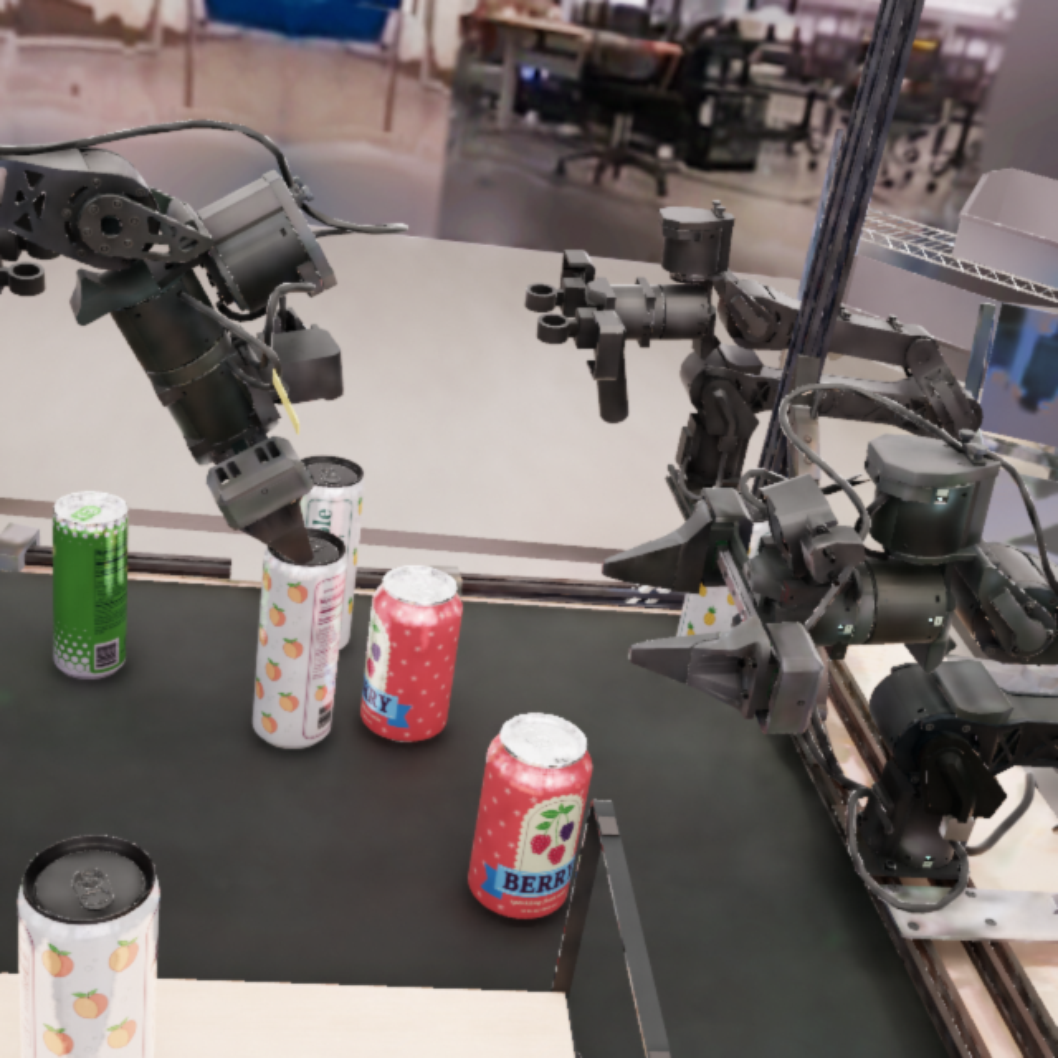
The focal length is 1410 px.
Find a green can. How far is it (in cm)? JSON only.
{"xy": [98, 543], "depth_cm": 101.1}
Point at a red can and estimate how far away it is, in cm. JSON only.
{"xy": [508, 863], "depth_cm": 87.2}
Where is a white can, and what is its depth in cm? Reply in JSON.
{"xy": [295, 614], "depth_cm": 96.8}
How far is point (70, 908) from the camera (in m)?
0.582
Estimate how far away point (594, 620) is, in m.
1.257
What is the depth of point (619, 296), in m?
1.409
